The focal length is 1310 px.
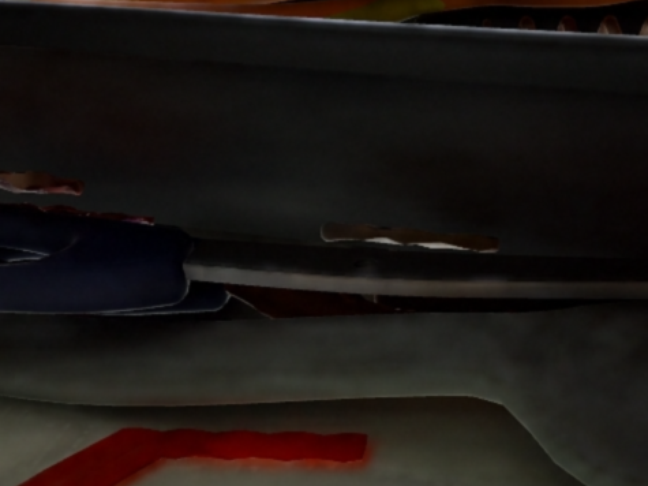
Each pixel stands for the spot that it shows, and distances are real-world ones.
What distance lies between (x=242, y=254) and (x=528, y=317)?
0.180ft

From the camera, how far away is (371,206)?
0.252 meters

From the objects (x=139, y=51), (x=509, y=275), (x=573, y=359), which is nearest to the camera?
(x=573, y=359)

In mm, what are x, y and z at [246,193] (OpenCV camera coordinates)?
(-16, -10, 263)

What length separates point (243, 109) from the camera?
0.245 meters

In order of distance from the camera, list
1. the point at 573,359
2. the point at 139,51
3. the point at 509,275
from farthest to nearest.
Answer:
the point at 139,51 > the point at 509,275 > the point at 573,359

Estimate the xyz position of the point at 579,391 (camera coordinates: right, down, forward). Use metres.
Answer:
(0.036, 0.021, 0.182)

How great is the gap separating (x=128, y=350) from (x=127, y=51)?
2.12 inches

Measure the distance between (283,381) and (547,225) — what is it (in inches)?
2.42

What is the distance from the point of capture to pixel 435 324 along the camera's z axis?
0.205 meters

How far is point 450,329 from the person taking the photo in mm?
202

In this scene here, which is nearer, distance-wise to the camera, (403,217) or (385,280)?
(385,280)

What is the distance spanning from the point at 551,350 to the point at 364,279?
0.037 meters

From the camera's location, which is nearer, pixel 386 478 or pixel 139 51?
pixel 386 478

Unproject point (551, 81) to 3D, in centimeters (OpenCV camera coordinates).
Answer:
(3.6, -2.5, 20.4)

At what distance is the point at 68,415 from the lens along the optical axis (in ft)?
0.755

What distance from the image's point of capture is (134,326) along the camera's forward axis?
0.782 ft

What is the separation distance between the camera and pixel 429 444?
20.9cm

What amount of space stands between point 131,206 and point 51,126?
0.024m

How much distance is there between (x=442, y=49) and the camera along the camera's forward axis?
0.687 feet

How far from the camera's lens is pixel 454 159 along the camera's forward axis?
0.234 metres

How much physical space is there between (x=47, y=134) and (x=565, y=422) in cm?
14.1

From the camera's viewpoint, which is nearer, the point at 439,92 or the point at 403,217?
the point at 439,92
